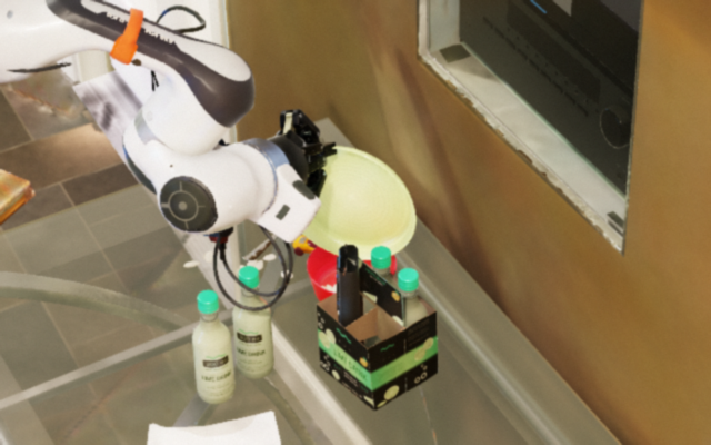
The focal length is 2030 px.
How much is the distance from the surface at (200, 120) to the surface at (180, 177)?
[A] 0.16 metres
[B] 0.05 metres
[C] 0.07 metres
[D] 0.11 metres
[C]
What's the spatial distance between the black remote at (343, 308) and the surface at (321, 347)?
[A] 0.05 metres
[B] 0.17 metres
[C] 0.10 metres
[C]
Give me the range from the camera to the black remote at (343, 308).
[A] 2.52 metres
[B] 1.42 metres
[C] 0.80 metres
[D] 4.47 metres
[A]
